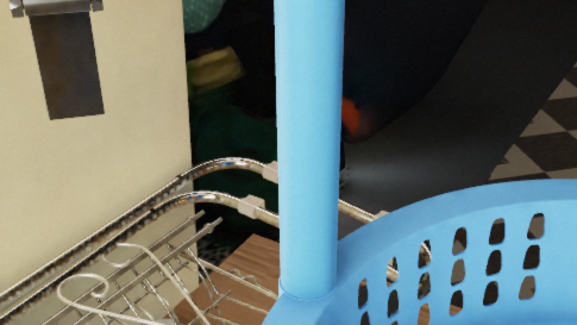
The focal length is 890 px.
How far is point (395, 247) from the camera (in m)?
0.365
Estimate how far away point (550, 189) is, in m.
0.402
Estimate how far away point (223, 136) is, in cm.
201.5
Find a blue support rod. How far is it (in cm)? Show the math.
Position in the image: (317, 112)
Edge pixels: (277, 147), (339, 147)
Span in the image = 339 − 277 = 62 px
Physical span ≈ 2.1 cm
Depth = focal length × physical span / span in the image = 890 × 2.1 / 62 = 30.1 cm
